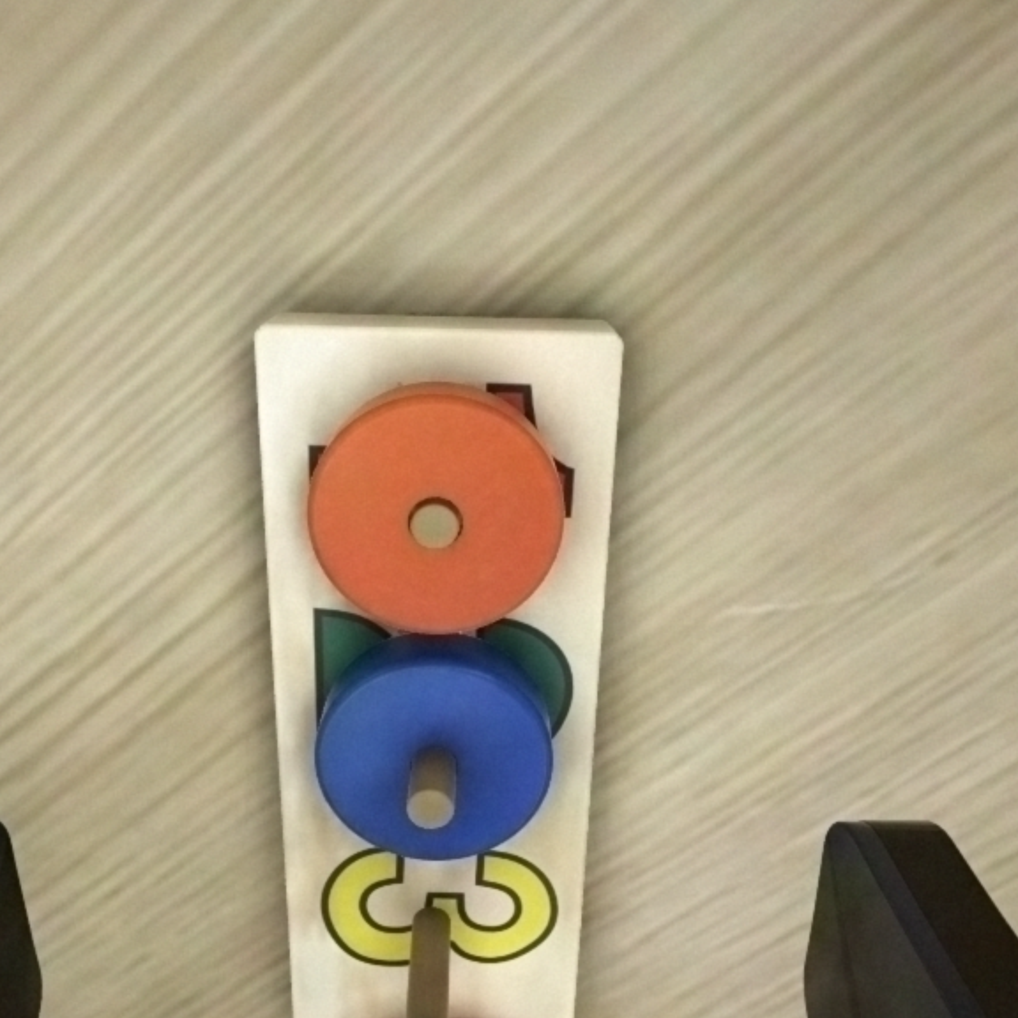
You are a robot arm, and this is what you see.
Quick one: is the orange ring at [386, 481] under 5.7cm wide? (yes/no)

Yes.

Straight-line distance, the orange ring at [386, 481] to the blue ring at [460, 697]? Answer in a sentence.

The straight-line distance between the orange ring at [386, 481] and the blue ring at [460, 697] is 3.6cm.

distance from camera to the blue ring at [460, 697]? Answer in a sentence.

The blue ring at [460, 697] has a depth from the camera of 13.3cm.

